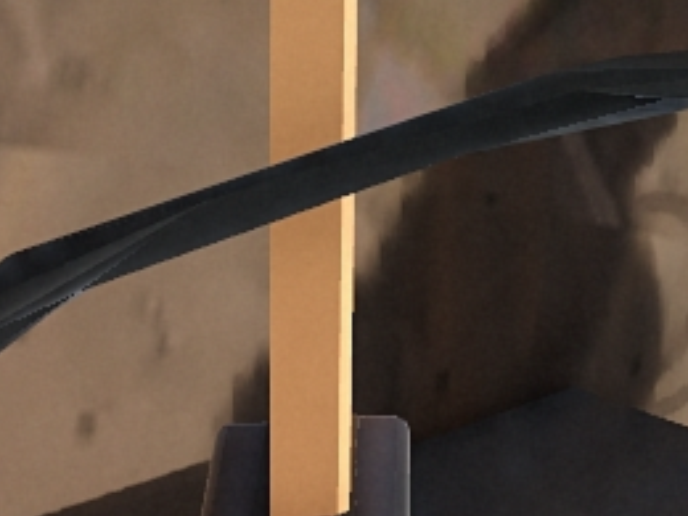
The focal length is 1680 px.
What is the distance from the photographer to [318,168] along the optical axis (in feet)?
0.34

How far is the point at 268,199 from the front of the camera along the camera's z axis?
0.336ft

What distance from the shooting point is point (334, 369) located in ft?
0.47

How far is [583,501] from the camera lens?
552 mm

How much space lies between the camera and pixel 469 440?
0.60 meters

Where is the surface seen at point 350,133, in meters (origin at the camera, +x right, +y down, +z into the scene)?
(0.001, -0.010, 0.140)

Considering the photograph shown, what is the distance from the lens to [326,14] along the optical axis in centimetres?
13.7

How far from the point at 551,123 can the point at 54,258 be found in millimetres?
32

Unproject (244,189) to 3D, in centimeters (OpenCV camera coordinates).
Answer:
(-0.6, -0.4, 10.1)

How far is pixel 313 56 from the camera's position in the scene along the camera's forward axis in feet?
0.45

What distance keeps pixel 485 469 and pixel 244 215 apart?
0.49 meters

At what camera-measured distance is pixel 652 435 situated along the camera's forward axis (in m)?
0.60

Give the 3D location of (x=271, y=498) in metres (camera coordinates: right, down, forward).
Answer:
(-0.006, 0.021, 0.148)

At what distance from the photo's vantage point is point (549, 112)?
10.5 centimetres
